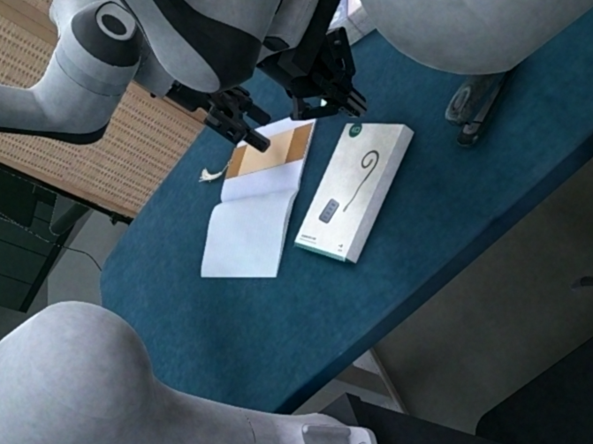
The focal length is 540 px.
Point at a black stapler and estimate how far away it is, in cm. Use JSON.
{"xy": [473, 108], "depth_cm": 59.5}
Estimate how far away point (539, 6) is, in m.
0.194
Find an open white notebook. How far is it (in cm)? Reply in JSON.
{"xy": [271, 193], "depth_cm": 89.1}
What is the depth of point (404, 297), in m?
0.627
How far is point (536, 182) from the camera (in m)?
0.552
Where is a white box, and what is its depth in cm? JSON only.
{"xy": [338, 229], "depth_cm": 71.3}
